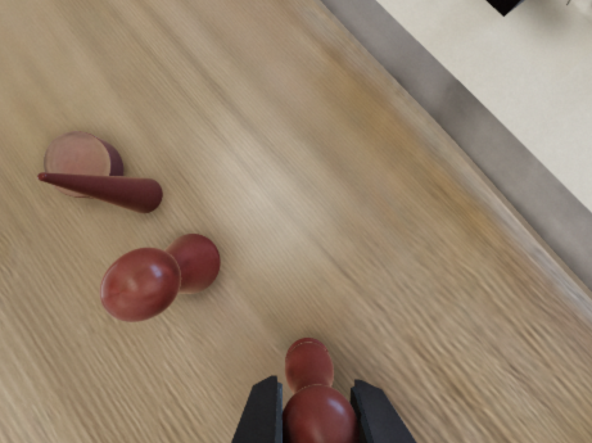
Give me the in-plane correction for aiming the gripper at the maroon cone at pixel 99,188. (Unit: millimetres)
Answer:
left 106 and up 81
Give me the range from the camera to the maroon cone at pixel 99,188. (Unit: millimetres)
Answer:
127
